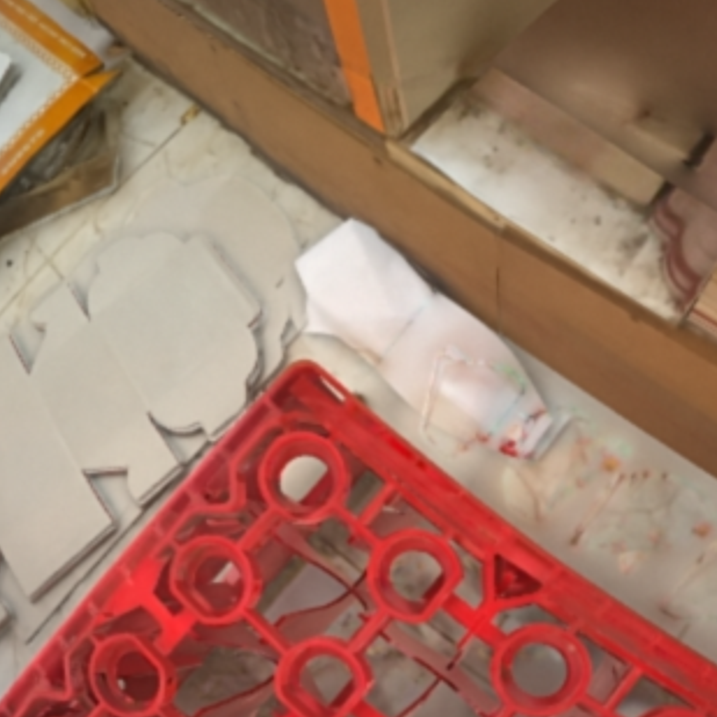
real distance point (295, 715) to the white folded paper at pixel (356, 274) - 35.5 centimetres
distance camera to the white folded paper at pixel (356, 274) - 59.1 centimetres
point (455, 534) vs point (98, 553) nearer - Point (455, 534)
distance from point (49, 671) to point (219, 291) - 35.3 centimetres
